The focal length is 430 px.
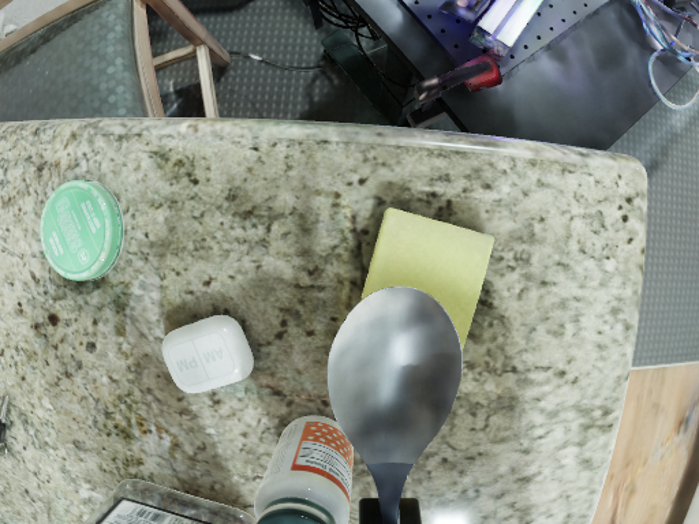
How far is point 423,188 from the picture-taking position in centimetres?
26.5

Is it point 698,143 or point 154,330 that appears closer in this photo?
point 154,330

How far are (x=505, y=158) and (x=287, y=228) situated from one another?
14.8cm

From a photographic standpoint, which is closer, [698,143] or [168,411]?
[168,411]

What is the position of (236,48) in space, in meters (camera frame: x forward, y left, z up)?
(1.208, 0.364, 0.663)

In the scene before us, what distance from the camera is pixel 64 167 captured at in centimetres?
27.5

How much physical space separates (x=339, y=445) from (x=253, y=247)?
0.135 m

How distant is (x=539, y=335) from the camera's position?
0.882ft

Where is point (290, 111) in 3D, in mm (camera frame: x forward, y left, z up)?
(1216, 180, 444)

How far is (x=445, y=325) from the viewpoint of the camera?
0.101 meters

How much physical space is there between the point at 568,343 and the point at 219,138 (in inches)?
10.83

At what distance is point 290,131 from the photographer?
26.7 cm

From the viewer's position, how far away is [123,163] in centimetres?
27.3

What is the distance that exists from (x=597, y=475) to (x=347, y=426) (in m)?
0.281

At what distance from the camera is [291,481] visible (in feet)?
0.647

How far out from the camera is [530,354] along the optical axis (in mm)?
270

